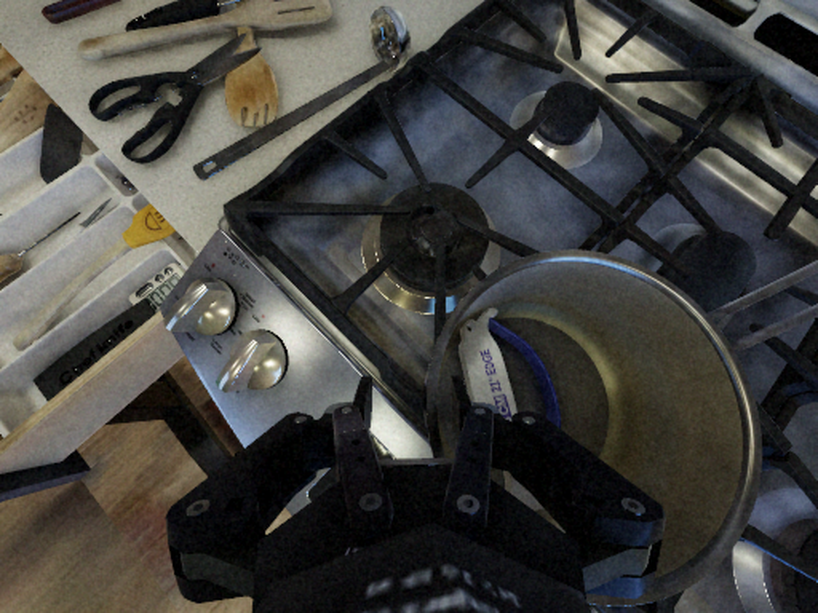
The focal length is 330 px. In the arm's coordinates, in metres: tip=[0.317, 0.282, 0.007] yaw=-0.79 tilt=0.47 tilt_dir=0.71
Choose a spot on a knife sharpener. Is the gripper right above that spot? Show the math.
Knife sharpener: at (481, 350)
Spot straight below the gripper: (408, 391)
Gap right in the picture ≈ 0.055 m
Gap up in the picture ≈ 0.030 m
Picture right, in the arm's axes = (cos(yaw), sin(yaw)) = (cos(-0.79), sin(-0.79)) = (0.704, -0.710)
Picture up, in the arm's axes = (-sin(yaw), cos(yaw)) = (0.710, 0.704)
Move = gap right × picture right + gap up × picture up = 0.055 × (0.704, -0.710) + 0.030 × (0.710, 0.704) = (0.060, -0.018) m
Target = tip + move = (0.317, 0.282) + (0.060, -0.018) = (0.377, 0.264) m
Distance to move = √(0.060² + (-0.018)²) = 0.063 m
Lined up (within 0.02 m)? 0.063 ≥ 0.02, so no
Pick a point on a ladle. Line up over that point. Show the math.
Ladle: at (385, 23)
Spot straight below the gripper: (408, 391)
Gap right in the picture ≈ -0.025 m
Gap up in the picture ≈ 0.414 m
Picture right, in the arm's axes = (cos(yaw), sin(yaw)) = (cos(-0.79), sin(-0.79)) = (0.704, -0.710)
Picture up, in the arm's axes = (-sin(yaw), cos(yaw)) = (0.710, 0.704)
Move = gap right × picture right + gap up × picture up = -0.025 × (0.704, -0.710) + 0.414 × (0.710, 0.704) = (0.276, 0.309) m
Target = tip + move = (0.317, 0.282) + (0.276, 0.309) = (0.593, 0.591) m
Distance to move = √(0.276² + 0.309²) = 0.414 m
Lined up before the move (within 0.02 m)? 0.414 ≥ 0.02, so no
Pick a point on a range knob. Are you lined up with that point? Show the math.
Range knob: at (198, 310)
Spot straight below the gripper: (408, 391)
Gap right in the picture ≈ -0.179 m
Gap up in the picture ≈ 0.068 m
Picture right, in the arm's axes = (cos(yaw), sin(yaw)) = (cos(-0.79), sin(-0.79)) = (0.704, -0.710)
Picture up, in the arm's axes = (-sin(yaw), cos(yaw)) = (0.710, 0.704)
Move = gap right × picture right + gap up × picture up = -0.179 × (0.704, -0.710) + 0.068 × (0.710, 0.704) = (-0.078, 0.175) m
Target = tip + move = (0.317, 0.282) + (-0.078, 0.175) = (0.239, 0.457) m
Distance to move = √((-0.078)² + 0.175²) = 0.192 m
Lined up (within 0.02 m)? 0.192 ≥ 0.02, so no
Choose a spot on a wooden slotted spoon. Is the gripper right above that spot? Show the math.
Wooden slotted spoon: at (240, 87)
Spot straight below the gripper: (408, 391)
Gap right in the picture ≈ -0.192 m
Gap up in the picture ≈ 0.341 m
Picture right, in the arm's axes = (cos(yaw), sin(yaw)) = (cos(-0.79), sin(-0.79)) = (0.704, -0.710)
Picture up, in the arm's axes = (-sin(yaw), cos(yaw)) = (0.710, 0.704)
Move = gap right × picture right + gap up × picture up = -0.192 × (0.704, -0.710) + 0.341 × (0.710, 0.704) = (0.107, 0.376) m
Target = tip + move = (0.317, 0.282) + (0.107, 0.376) = (0.424, 0.658) m
Distance to move = √(0.107² + 0.376²) = 0.391 m
Lined up (within 0.02 m)? 0.391 ≥ 0.02, so no
